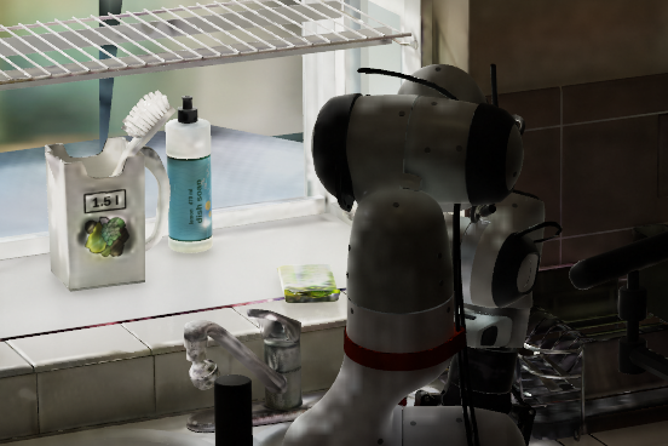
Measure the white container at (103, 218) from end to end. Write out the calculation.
Real size ≈ 19.6 cm
Edge pixels: (106, 140), (112, 285)
Size in pixels = sqrt((112 - 106)^2 + (285 - 140)^2) = 145 px
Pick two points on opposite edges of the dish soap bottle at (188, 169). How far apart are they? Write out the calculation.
Real size ≈ 17.9 cm
Edge pixels: (187, 123), (191, 253)
Size in pixels = sqrt((191 - 187)^2 + (253 - 123)^2) = 130 px
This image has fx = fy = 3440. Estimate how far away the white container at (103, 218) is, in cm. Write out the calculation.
Depth = focal length * real size / size in pixels = 3440 * 19.6 / 145 = 465.0 cm
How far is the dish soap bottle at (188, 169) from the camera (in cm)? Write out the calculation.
Depth = focal length * real size / size in pixels = 3440 * 17.9 / 130 = 473.7 cm
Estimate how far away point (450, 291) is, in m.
3.50
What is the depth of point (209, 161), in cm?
464.4
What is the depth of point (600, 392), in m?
4.17
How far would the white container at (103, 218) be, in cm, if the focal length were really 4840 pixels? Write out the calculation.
Depth = focal length * real size / size in pixels = 4840 * 19.6 / 145 = 654.2 cm
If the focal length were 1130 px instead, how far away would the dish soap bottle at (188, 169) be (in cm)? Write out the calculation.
Depth = focal length * real size / size in pixels = 1130 * 17.9 / 130 = 155.6 cm
